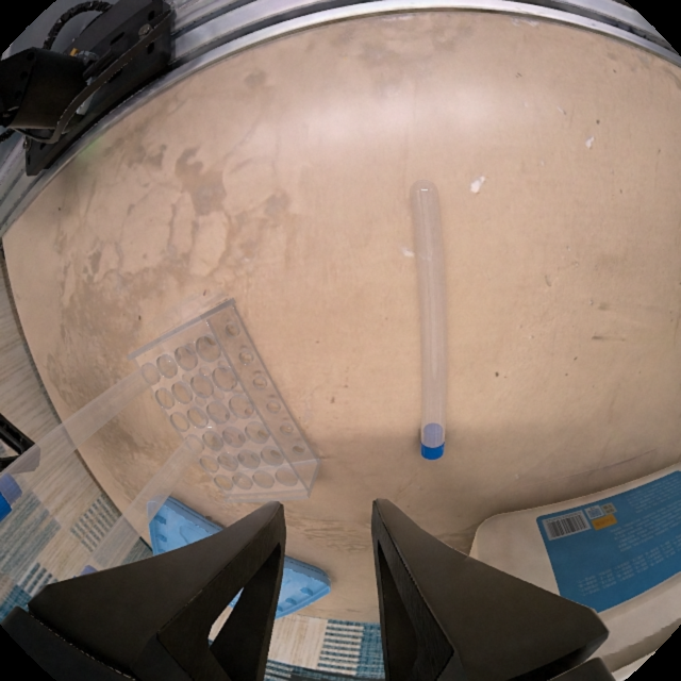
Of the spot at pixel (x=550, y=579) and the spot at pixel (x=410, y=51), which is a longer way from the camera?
spot at pixel (x=550, y=579)

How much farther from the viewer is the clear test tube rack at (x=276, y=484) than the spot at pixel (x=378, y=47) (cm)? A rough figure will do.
8

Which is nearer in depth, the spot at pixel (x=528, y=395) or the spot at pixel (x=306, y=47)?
spot at pixel (x=306, y=47)

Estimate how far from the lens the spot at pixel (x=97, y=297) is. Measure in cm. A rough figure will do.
20

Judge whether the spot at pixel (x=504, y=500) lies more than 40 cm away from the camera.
no

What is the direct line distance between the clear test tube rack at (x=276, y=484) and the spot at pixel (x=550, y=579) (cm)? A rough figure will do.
21

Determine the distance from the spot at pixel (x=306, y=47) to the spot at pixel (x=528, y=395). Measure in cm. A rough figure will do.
24

